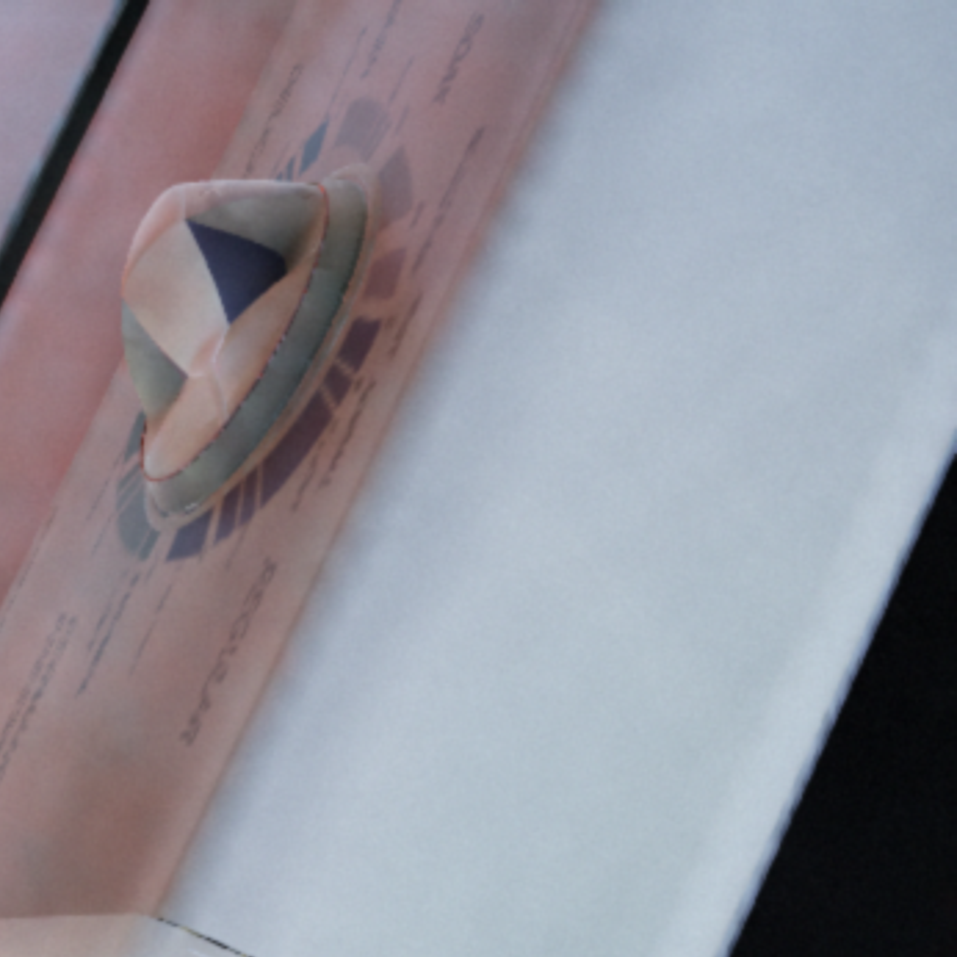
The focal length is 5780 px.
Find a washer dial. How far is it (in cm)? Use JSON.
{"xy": [200, 275], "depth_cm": 97.9}
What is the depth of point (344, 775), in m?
0.895
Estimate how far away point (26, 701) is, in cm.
101.0
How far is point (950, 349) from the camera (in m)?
0.911
